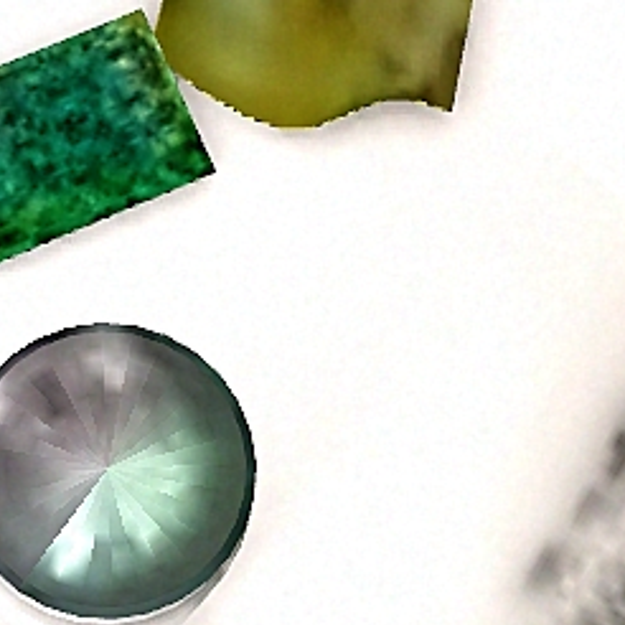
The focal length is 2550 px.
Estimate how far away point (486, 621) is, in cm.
57.6
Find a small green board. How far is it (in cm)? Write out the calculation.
Position in the image: (102, 97)
Opposite edges: (22, 56), (92, 223)
Size in pixels = √((92 − 22)² + (223 − 56)²) = 181 px
Actual size ≈ 4.1 cm
Distance = focal length × actual size ÷ size in pixels = 2550 × 4.1 ÷ 181 = 57.8 cm
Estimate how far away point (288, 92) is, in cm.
57.6
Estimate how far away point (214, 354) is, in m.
0.573
